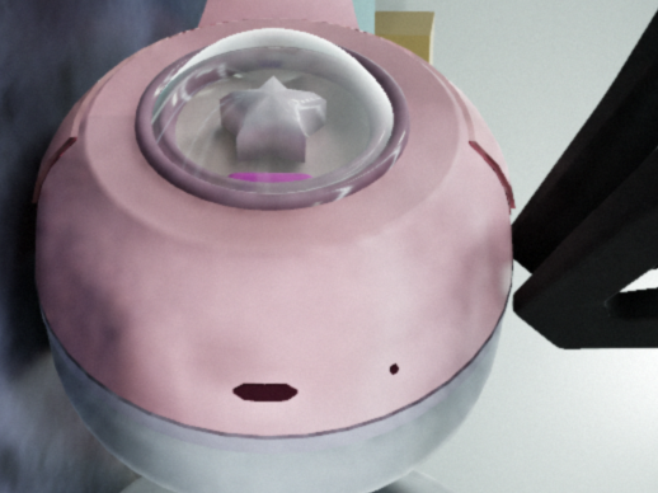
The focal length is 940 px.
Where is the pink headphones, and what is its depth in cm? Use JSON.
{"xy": [322, 252], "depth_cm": 13.4}
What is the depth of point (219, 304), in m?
0.13
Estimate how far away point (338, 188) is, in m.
0.14
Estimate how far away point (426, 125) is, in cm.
15.5
